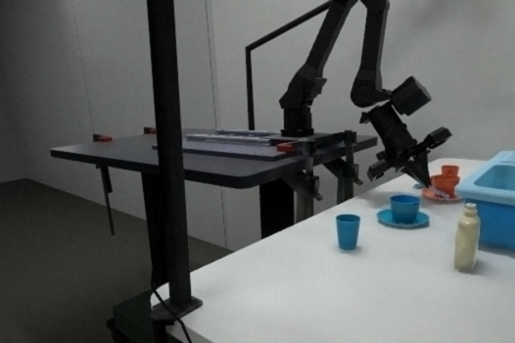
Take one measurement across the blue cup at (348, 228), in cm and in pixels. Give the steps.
Physical size ≈ 6.4 cm
Edge pixels: (348, 213), (348, 249)
Apparent size = 249 - 213 = 36 px
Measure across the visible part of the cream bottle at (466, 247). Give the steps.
Physical size ≈ 7.8 cm
Edge pixels: (464, 270), (469, 217)
Apparent size = √((469 - 464)² + (270 - 217)²) = 53 px
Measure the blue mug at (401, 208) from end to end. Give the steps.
Physical size ≈ 5.3 cm
Edge pixels: (390, 208), (419, 208)
Apparent size = 419 - 390 = 29 px
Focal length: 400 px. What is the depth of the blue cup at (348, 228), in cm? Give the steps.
Depth = focal length · physical size / apparent size = 400 · 6.4 / 36 = 71.1 cm
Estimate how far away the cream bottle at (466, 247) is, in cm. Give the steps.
Depth = focal length · physical size / apparent size = 400 · 7.8 / 53 = 58.9 cm
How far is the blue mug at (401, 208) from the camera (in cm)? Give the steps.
Depth = focal length · physical size / apparent size = 400 · 5.3 / 29 = 73.1 cm
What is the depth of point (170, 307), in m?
0.52
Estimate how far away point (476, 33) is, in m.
1.24
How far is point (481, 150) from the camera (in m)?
1.30
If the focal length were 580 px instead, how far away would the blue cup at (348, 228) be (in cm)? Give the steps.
Depth = focal length · physical size / apparent size = 580 · 6.4 / 36 = 103.1 cm
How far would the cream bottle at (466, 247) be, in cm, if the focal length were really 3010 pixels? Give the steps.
Depth = focal length · physical size / apparent size = 3010 · 7.8 / 53 = 443.0 cm
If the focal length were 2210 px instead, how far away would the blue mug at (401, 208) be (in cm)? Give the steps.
Depth = focal length · physical size / apparent size = 2210 · 5.3 / 29 = 403.9 cm
